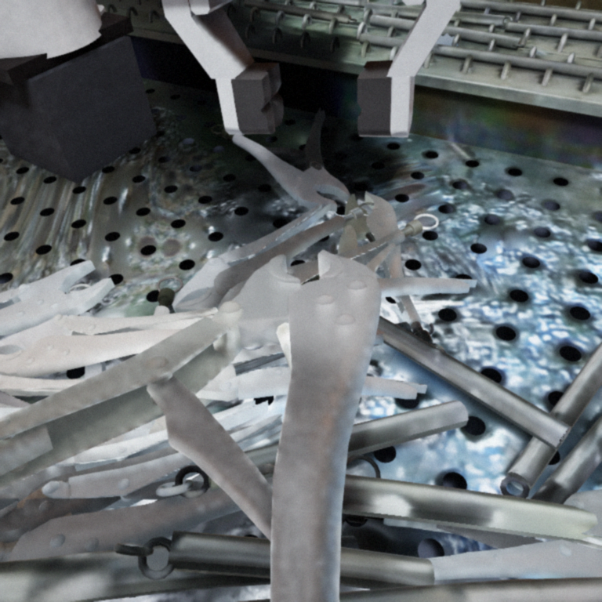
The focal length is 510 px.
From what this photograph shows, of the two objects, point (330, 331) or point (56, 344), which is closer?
point (330, 331)

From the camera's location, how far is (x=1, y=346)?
428mm

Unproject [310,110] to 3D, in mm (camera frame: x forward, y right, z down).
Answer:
(730, 14, -274)

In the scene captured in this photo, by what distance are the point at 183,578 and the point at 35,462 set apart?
15.3cm

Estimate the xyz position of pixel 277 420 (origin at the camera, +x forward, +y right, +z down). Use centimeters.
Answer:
(34.2, -1.6, 8.0)

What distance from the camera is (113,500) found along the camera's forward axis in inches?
11.59

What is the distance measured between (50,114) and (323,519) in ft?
1.998

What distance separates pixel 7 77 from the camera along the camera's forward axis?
1.747ft

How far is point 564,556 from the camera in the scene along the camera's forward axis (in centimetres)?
29.6

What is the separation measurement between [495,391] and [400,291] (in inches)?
4.85

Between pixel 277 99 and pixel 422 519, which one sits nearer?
pixel 277 99

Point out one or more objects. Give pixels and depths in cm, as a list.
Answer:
- open grey pliers (85, 419): 14.5 cm
- grey metal rod (505, 513): 29.8 cm

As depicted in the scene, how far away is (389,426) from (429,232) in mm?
338

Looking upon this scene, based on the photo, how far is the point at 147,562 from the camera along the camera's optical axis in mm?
249

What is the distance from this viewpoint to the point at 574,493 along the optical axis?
1.063ft

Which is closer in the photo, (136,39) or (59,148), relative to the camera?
(59,148)

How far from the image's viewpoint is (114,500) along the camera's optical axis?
0.295m

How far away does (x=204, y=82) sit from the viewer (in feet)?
2.589
